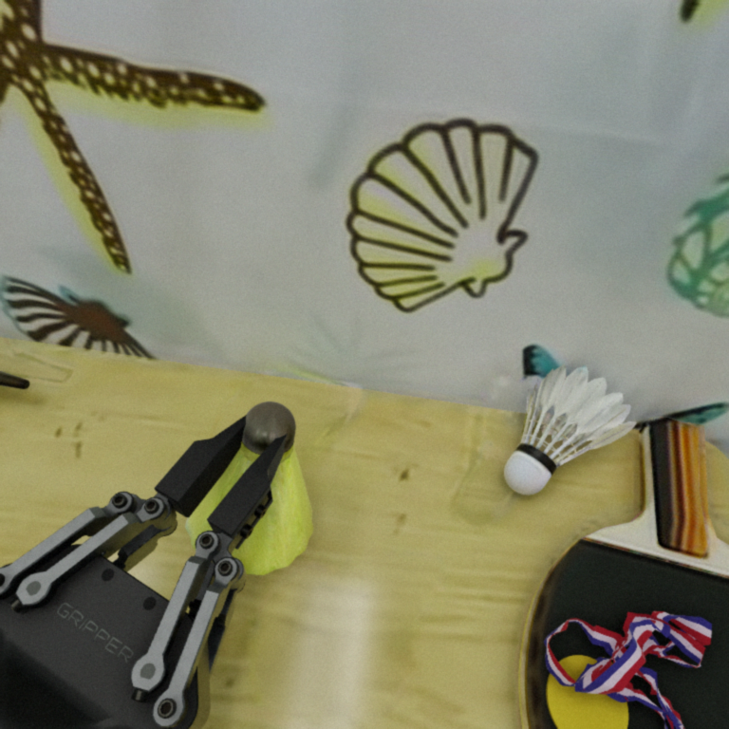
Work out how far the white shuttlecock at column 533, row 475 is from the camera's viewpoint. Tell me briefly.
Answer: That's 11.6 inches.
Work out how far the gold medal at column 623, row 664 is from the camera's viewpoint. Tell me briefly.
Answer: That's 8.5 inches.
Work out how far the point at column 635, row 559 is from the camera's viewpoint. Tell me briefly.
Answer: That's 10.9 inches.
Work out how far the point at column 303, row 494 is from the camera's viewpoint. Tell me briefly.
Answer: That's 10.4 inches.
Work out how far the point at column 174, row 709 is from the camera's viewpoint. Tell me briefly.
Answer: That's 6.1 inches.
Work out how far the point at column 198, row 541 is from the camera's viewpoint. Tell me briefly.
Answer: That's 7.6 inches.
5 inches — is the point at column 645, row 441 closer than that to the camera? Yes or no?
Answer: no
